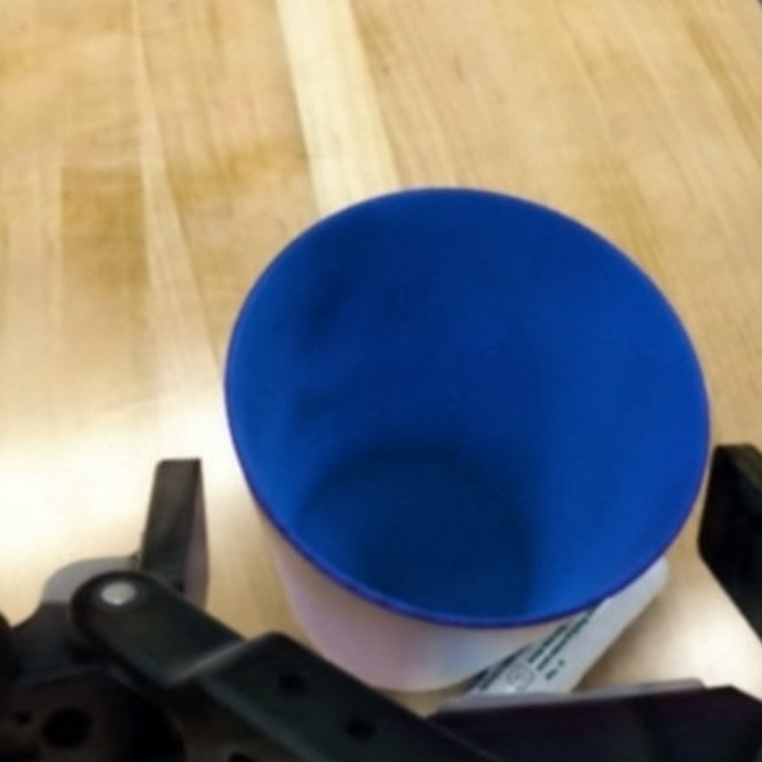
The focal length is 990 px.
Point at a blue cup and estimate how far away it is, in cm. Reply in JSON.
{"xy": [404, 381], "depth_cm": 22.4}
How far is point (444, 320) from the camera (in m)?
0.205
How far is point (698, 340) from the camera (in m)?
0.273
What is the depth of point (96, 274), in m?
0.283
